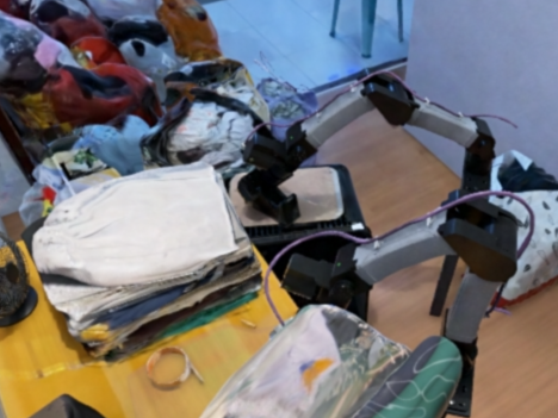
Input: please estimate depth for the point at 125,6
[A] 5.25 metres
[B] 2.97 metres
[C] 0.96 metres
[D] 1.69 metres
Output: [B] 2.97 metres
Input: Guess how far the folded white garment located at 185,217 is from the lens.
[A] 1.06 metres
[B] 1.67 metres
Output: [A] 1.06 metres
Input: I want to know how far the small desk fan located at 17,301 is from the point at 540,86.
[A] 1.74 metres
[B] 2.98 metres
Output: [A] 1.74 metres
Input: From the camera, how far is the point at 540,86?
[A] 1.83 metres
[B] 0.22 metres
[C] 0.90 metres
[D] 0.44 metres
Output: [A] 1.83 metres
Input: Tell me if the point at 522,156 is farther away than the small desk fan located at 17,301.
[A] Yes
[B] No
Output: [A] Yes
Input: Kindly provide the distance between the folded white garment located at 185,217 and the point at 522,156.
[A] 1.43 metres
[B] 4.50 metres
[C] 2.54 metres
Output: [A] 1.43 metres
